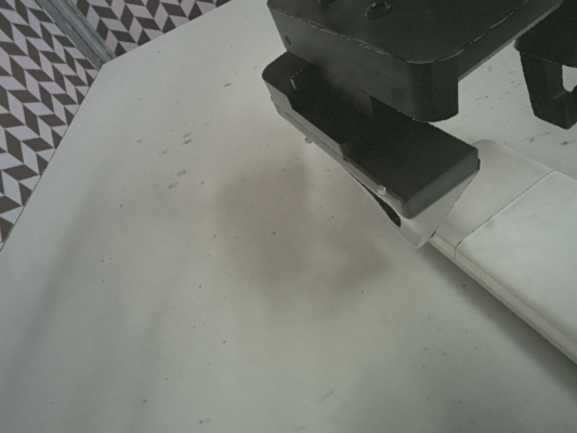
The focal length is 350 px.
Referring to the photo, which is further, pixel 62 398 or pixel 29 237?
pixel 29 237

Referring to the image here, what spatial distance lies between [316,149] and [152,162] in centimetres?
15.8

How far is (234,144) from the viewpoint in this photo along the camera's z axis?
0.911 ft

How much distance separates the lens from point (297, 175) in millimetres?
230

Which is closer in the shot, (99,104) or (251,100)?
(251,100)

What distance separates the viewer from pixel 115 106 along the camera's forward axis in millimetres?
417

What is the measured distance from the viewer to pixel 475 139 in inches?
7.64

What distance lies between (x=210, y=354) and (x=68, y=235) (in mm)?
193

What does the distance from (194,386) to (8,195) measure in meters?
0.356

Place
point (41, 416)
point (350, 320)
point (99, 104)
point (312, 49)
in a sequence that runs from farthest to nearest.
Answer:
1. point (99, 104)
2. point (41, 416)
3. point (350, 320)
4. point (312, 49)

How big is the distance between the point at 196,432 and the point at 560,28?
0.189 m

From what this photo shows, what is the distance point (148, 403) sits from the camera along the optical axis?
0.574 ft

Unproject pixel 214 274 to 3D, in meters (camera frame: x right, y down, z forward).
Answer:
(-0.044, 0.034, 0.208)

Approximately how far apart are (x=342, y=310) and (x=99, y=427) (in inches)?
5.46

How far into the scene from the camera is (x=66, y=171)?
365mm

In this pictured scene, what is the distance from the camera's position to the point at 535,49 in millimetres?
85

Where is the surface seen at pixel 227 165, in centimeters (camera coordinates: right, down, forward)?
(-4.6, -3.9, 26.5)

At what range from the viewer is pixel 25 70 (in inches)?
17.72

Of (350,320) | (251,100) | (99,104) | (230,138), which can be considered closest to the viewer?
(350,320)

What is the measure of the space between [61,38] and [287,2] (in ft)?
1.962

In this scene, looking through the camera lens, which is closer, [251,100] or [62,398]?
[62,398]

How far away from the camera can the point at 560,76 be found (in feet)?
0.478

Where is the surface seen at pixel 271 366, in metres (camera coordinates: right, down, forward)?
(-0.008, 0.070, 0.163)
